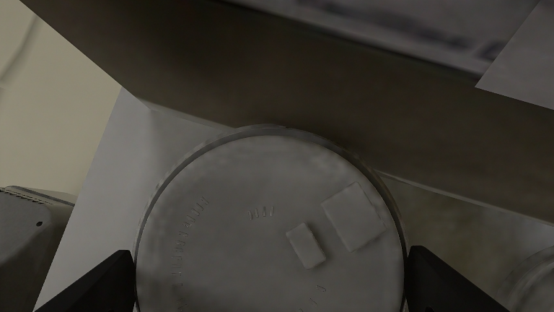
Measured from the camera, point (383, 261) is 9 cm away.
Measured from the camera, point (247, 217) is 9 cm away.
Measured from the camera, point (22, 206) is 68 cm away.
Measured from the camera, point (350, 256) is 9 cm away.
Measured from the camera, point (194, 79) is 9 cm away.
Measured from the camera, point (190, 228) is 9 cm away.
